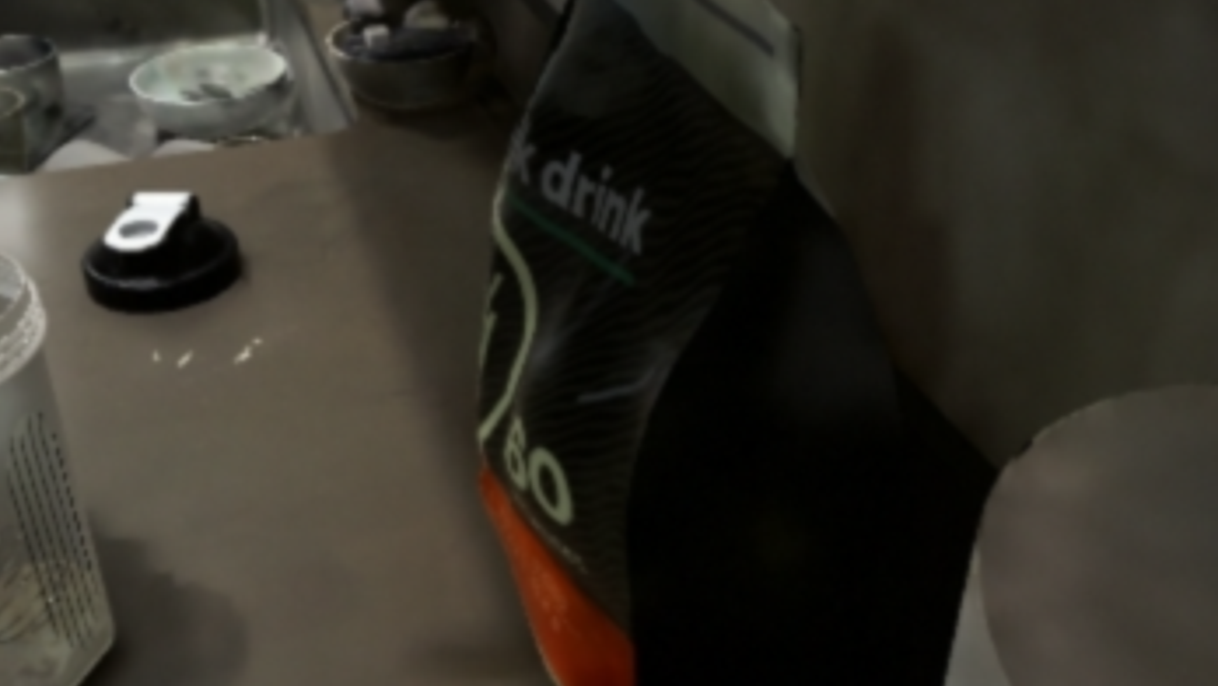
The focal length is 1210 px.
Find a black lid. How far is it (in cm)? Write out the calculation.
Location: (176, 260)
Endpoints: (84, 253), (241, 253)
Apparent span = 241 - 84 = 157 px
True span ≈ 9.7 cm
Distance from the camera = focal length × true span / apparent span = 1210 × 9.7 / 157 = 74.8 cm
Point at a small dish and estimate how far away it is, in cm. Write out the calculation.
Location: (425, 71)
Endpoints: (333, 59), (472, 59)
Apparent span = 472 - 333 = 139 px
True span ≈ 11.4 cm
Distance from the camera = focal length × true span / apparent span = 1210 × 11.4 / 139 = 99.2 cm
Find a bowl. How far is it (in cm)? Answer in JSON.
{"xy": [169, 75], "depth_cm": 144.7}
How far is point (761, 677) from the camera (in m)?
0.486
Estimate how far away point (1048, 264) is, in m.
0.456
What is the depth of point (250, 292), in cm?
78.8
